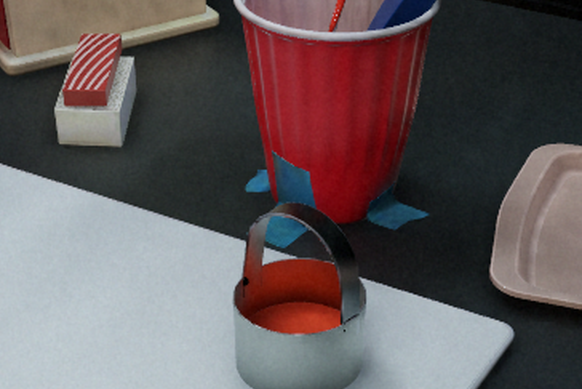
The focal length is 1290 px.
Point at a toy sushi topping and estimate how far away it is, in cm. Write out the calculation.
Position in the image: (82, 80)
Edges: (70, 64), (114, 76)
Size in the image = √((114 - 70)² + (76 - 64)²) = 46 px
True size ≈ 2.7 cm
Depth = focal length × true size / size in the image = 1290 × 2.7 / 46 = 75.7 cm
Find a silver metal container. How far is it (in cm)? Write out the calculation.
Position in the image: (255, 348)
Edges: (233, 300), (366, 300)
Size in the image = 366 - 233 = 133 px
True size ≈ 5.6 cm
Depth = focal length × true size / size in the image = 1290 × 5.6 / 133 = 54.3 cm
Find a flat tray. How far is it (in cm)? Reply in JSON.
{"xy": [573, 218], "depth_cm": 64.8}
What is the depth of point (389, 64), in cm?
59.4
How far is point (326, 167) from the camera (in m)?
0.62
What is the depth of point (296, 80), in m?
0.60
